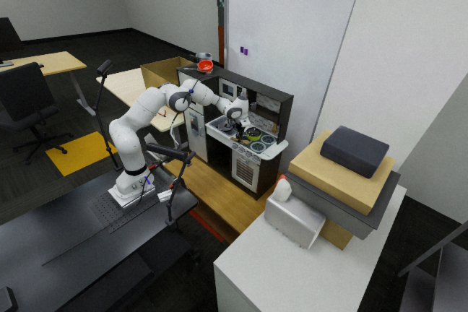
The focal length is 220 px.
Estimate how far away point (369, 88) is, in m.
1.115
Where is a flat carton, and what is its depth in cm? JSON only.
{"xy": [354, 183], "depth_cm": 75.5}
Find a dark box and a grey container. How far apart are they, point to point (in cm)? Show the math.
Dark box: pixel (365, 158), depth: about 75.1 cm
Grey container: pixel (305, 226), depth: about 78.8 cm
Gap across the image: about 31.2 cm
Depth gap = 78.8 - 75.1 = 3.7 cm
Distance = sqrt(gap across the image^2 + depth gap^2) = sqrt(31.2^2 + 3.7^2) = 31.4 cm
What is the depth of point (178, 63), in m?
2.598
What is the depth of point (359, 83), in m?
1.135
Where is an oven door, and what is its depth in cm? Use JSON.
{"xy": [243, 173], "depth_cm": 186.8}
